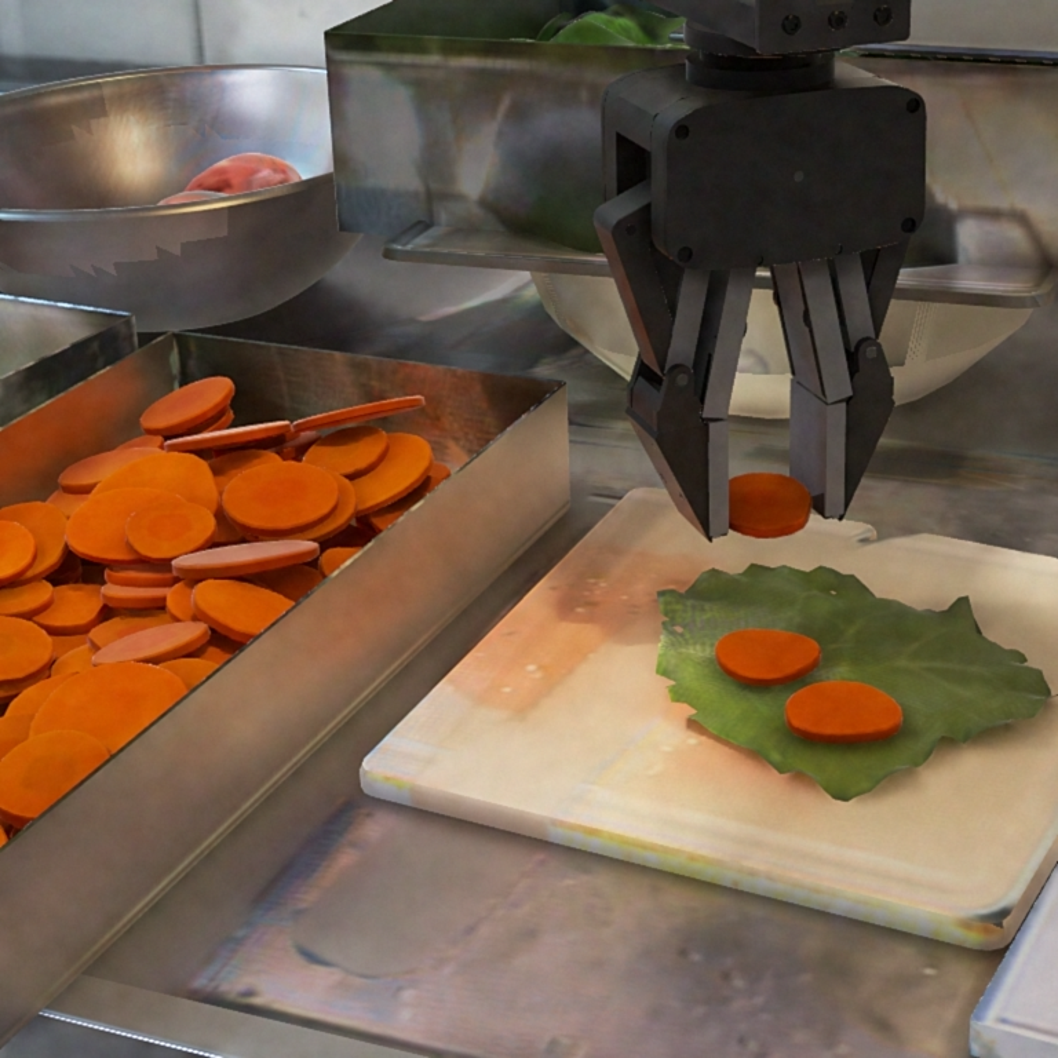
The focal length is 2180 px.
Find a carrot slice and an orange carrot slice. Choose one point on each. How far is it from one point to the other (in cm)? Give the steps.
Carrot slice: at (762, 514), depth ~ 65.8 cm
Orange carrot slice: at (284, 489), depth ~ 71.6 cm
Difference in the image plane ~ 15.1 cm
Depth difference = 71.6 - 65.8 = 5.8 cm
Distance = sqrt(difference in the image plane**2 + depth difference**2) = sqrt(15.1**2 + 5.8**2) = 16.2 cm
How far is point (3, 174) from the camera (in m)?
1.063
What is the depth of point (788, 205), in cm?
60.5
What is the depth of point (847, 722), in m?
0.606
